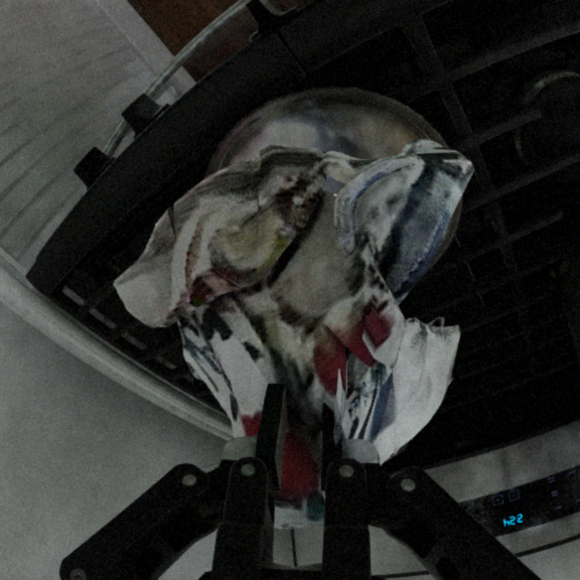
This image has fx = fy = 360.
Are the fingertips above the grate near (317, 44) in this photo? No.
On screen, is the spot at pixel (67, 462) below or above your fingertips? The spot at pixel (67, 462) appears below the fingertips in the photo.
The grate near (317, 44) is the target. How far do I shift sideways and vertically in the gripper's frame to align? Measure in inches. It's 0.2in right and 6.1in up.
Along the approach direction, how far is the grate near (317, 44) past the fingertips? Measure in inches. Still 4.7in.
